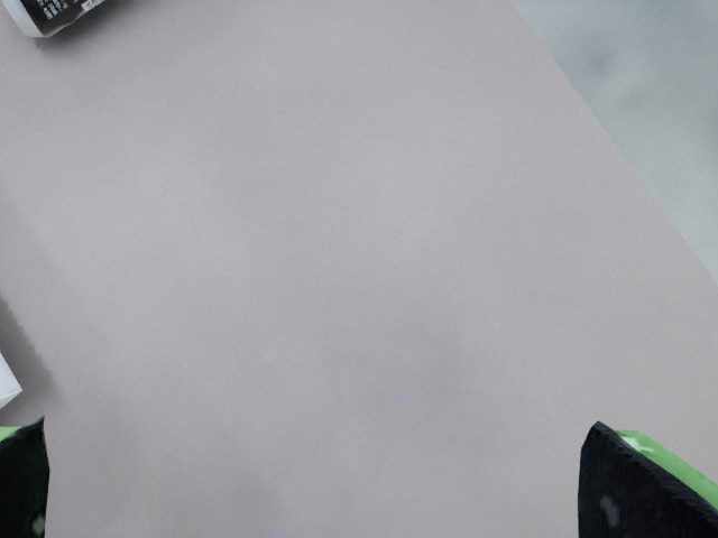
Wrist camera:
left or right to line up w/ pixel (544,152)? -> Right.
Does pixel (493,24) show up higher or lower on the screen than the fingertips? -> Higher.
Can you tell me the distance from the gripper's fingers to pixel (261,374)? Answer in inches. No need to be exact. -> About 6 in.
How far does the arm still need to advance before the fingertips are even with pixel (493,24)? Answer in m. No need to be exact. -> About 0.20 m.
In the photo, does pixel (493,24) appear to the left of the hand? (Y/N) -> N.
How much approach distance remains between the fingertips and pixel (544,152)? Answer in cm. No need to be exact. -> About 18 cm.
